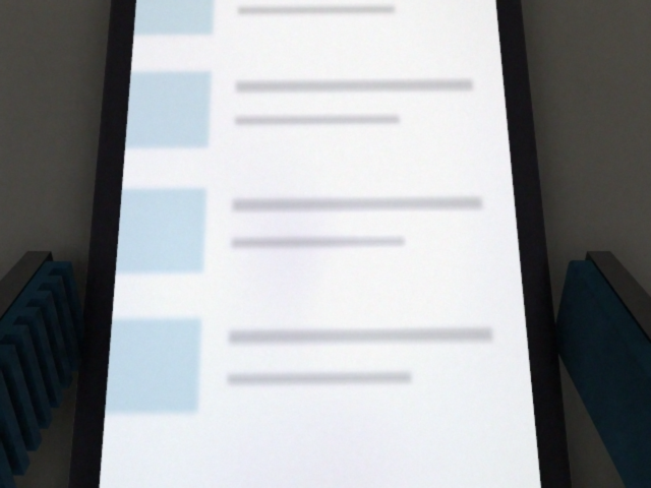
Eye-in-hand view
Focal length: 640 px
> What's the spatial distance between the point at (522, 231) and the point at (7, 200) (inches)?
roughly 3.7 inches
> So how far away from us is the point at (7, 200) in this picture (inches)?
Approximately 4.8 inches.
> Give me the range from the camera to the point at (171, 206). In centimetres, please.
Looks like 10.6 centimetres.
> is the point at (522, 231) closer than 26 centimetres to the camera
Yes
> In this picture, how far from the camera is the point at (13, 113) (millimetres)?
The point at (13, 113) sits about 127 millimetres away.
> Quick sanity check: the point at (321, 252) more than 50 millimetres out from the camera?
Yes
